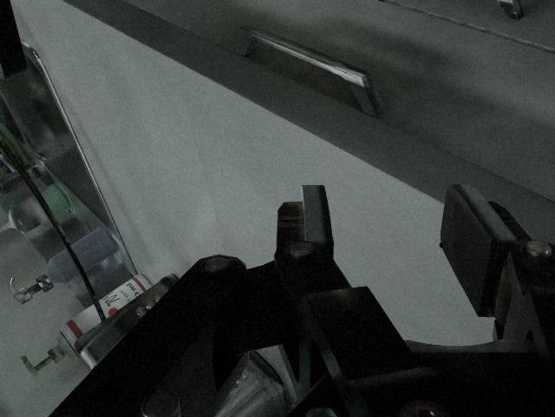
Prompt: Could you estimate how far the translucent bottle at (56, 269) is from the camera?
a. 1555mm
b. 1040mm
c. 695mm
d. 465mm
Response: b.

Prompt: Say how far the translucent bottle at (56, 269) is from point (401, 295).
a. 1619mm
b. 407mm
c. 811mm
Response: c.

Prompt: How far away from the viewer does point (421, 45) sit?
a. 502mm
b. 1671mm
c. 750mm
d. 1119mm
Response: a.

